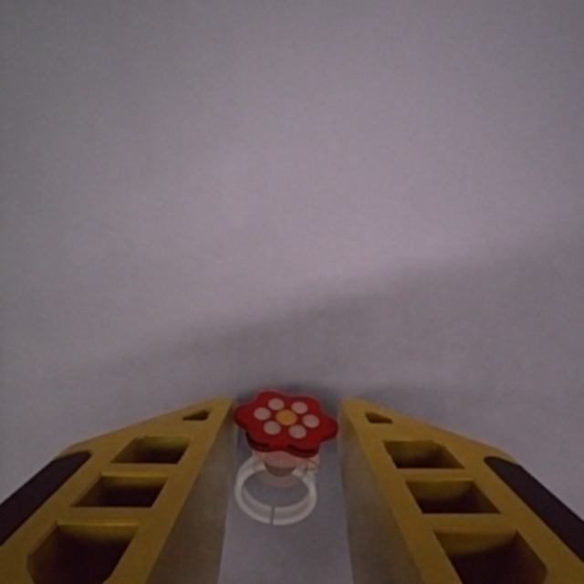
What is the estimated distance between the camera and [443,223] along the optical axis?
0.108 meters

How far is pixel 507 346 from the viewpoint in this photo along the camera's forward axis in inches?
4.52

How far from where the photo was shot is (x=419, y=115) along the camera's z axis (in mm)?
102

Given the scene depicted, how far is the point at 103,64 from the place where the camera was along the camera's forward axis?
3.92 inches

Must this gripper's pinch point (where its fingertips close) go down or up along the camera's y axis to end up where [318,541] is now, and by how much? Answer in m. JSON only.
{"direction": "down", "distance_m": 0.053}

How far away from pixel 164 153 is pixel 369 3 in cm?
6.4

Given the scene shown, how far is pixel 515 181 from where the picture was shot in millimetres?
105

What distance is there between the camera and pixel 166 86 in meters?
0.101

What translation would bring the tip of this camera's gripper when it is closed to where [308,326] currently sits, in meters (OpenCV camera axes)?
(0.007, -0.020, 0.017)

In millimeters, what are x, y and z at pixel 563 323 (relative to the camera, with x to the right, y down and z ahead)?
(80, 9, 113)

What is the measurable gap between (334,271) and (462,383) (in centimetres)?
5.3

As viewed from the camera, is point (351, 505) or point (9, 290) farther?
point (9, 290)

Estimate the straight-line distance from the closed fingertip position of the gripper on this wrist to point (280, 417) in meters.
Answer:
0.008

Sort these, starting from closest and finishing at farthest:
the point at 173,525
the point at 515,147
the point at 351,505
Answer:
the point at 173,525
the point at 351,505
the point at 515,147

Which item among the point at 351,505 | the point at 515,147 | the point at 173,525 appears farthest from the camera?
the point at 515,147

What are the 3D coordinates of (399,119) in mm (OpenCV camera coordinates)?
(28, -46, 102)

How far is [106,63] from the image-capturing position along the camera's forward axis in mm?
100

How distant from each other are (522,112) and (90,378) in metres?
0.143

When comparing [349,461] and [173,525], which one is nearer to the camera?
[173,525]

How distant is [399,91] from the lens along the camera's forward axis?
101 mm

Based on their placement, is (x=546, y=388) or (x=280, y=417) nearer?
(x=280, y=417)

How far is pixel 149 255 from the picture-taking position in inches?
4.32

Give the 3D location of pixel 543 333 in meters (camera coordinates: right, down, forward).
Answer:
(0.074, 0.012, 0.114)

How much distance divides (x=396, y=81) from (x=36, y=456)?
155 millimetres

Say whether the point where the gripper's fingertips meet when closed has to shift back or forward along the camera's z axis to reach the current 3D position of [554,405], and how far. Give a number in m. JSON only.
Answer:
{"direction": "forward", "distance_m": 0.022}

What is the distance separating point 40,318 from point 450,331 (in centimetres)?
12.1

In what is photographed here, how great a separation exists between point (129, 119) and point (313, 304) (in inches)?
2.78
